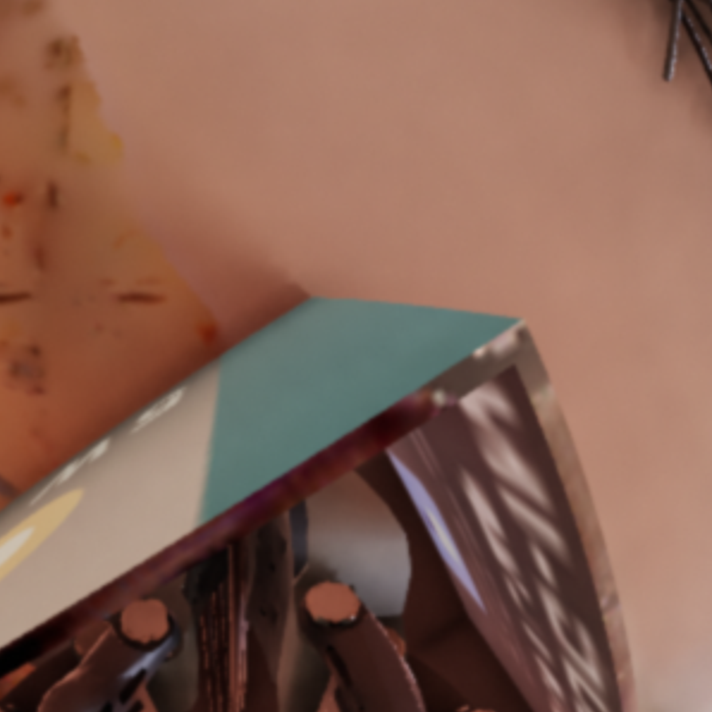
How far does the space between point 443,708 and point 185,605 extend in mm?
49

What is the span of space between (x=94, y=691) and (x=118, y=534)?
0.03 meters

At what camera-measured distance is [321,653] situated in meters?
0.07

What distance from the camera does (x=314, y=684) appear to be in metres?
0.07

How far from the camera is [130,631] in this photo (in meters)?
0.07

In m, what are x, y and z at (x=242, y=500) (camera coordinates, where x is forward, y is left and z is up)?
(0.037, 0.008, -0.011)

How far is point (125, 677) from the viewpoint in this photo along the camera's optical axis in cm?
5.9

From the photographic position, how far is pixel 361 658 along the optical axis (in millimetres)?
63

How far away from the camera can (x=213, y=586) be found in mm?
103

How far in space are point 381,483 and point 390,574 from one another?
0.254 ft

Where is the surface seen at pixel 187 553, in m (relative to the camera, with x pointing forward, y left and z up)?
(0.037, 0.013, -0.015)

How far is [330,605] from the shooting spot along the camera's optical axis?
0.07 meters

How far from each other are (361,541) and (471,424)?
1.17 inches

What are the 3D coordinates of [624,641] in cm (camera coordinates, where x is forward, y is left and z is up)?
(5.0, -3.3, -3.0)

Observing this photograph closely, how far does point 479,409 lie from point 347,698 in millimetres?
43

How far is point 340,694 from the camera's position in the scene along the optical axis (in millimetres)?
63

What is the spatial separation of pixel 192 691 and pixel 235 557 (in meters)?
0.03

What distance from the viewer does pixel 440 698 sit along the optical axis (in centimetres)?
7.7
